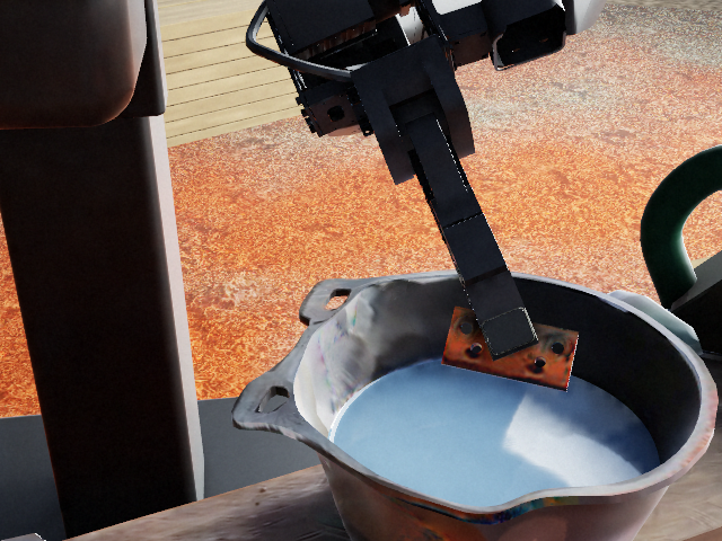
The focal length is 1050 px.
Query: Need the closer of the orange metal plate at 456,356 and pixel 636,285 to the camera.
Result: The orange metal plate at 456,356, I think.
Query: Distance of pixel 70,360 from the lens?
Result: Roughly 1.068 m from the viewpoint.
Query: How far apart are the orange metal plate at 456,356 and pixel 381,92 in real space, point to point?
Result: I get 0.156 m.
Query: Is distance camera to pixel 465,524 smaller than 0.3 m? Return a boolean.
Result: false
Query: At what distance from the camera does pixel 381,92 appear?
Result: I'd say 0.600 m.
Query: What's the length of the vector from pixel 158,526 to pixel 465,524?
Result: I'd say 0.215 m.
Query: What's the distance to pixel 551,299 from the camera position?
Result: Maybe 0.699 m.
Query: Seen from the camera, which is farther off, pixel 158,526 or pixel 80,434?
Result: Pixel 80,434 is further away.
